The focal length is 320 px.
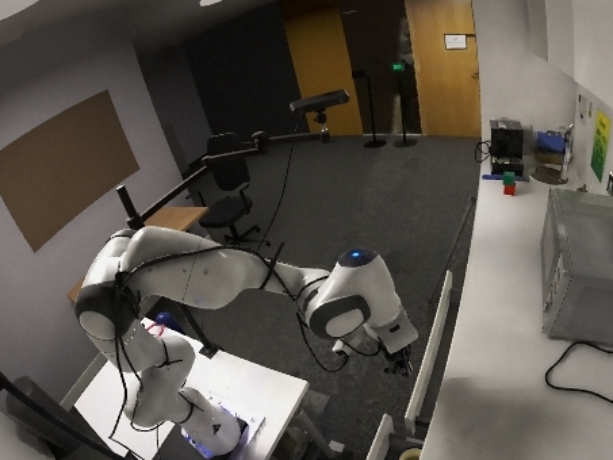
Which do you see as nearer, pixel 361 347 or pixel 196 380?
pixel 196 380

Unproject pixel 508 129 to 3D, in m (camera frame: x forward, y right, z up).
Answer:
(1.389, 1.009, 0.549)

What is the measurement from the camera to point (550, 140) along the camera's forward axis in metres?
1.429

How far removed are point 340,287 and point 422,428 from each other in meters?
0.589

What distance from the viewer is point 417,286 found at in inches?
86.53

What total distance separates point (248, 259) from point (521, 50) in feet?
5.837

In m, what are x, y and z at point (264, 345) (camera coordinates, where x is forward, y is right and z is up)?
(2.126, -0.302, -0.786)

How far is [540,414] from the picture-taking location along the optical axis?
527mm

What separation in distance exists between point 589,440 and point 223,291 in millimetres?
849

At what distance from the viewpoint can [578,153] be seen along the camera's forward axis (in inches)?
50.96

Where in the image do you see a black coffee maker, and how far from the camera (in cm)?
(512, 135), 139.1 cm

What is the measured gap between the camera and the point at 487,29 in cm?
133.8

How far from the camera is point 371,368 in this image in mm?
1749

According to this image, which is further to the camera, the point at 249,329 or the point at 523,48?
the point at 249,329

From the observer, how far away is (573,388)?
1.723ft

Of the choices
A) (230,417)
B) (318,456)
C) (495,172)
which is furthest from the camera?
(495,172)

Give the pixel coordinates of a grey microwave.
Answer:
[590, 253]

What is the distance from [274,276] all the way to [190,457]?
710 millimetres

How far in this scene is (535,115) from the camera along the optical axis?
145.8 centimetres
